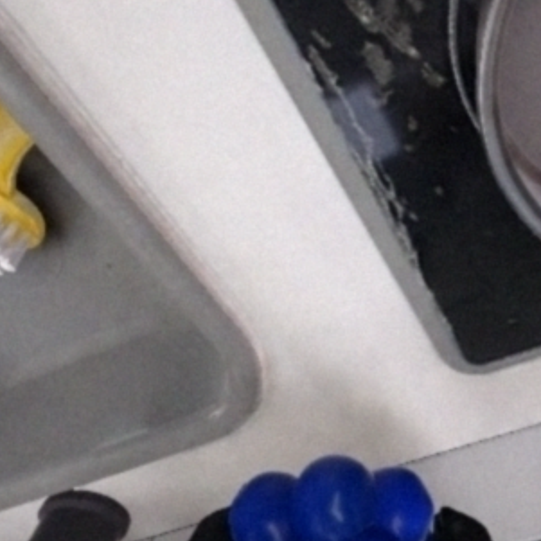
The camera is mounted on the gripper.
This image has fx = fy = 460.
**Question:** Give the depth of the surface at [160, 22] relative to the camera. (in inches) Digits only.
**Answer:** 4.1

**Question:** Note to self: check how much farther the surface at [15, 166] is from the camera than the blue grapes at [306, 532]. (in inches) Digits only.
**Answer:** 3.9

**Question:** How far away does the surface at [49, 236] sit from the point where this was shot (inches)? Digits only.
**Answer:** 9.3

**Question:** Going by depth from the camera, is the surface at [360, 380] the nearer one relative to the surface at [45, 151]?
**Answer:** Nope

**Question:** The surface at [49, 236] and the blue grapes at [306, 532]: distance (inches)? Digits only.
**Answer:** 7.3

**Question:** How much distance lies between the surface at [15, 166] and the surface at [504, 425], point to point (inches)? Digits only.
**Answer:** 8.3

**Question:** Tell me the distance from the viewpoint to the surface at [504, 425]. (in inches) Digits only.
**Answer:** 6.6

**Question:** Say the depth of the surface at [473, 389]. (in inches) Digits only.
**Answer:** 6.3

